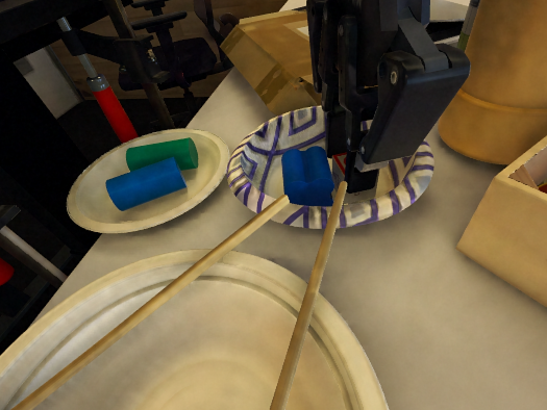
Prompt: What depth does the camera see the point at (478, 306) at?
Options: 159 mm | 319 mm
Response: 159 mm

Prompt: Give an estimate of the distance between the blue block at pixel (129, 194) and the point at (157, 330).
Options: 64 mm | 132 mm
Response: 132 mm

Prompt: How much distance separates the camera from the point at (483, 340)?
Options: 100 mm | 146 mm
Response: 146 mm

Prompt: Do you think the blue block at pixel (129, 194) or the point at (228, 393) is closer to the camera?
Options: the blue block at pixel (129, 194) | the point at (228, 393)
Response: the point at (228, 393)

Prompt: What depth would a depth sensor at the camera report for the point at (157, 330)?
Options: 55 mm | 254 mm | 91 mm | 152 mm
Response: 152 mm

